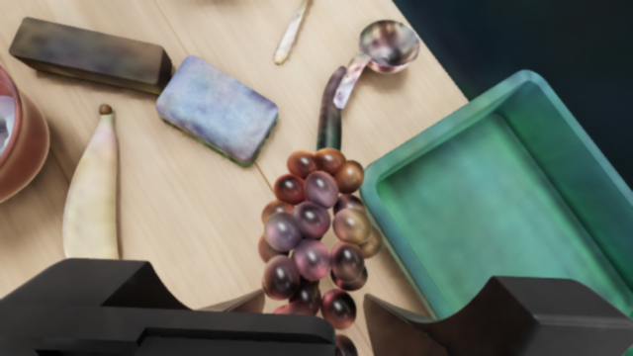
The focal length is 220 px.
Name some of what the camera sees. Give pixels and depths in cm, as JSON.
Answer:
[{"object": "metal utensil", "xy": [278, 54], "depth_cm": 27.7}, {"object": "blue grey sponge", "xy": [244, 134], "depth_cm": 23.2}, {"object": "red brown bowl", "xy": [36, 133], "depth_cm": 18.3}, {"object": "black eraser block", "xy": [143, 73], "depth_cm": 22.2}]

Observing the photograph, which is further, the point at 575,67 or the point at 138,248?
the point at 575,67

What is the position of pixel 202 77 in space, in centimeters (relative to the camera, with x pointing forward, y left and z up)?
(23.7, 12.2, 10.7)

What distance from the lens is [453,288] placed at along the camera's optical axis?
0.822ft

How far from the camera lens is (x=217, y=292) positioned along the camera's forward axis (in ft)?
0.703

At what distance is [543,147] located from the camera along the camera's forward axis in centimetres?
29.3

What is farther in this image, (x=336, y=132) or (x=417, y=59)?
(x=417, y=59)

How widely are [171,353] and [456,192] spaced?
0.314 metres

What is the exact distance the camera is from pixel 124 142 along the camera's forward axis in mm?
228

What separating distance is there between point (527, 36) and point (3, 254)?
0.656 meters

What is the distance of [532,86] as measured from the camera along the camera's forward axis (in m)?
0.273

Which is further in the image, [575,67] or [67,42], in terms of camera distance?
[575,67]

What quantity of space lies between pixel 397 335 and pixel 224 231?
186mm

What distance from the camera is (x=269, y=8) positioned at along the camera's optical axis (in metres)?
0.293

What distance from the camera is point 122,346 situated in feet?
0.107

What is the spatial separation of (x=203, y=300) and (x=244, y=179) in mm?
122

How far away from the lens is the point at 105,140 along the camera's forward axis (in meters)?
0.213

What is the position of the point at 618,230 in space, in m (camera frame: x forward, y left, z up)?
(0.273, -0.371, -0.065)
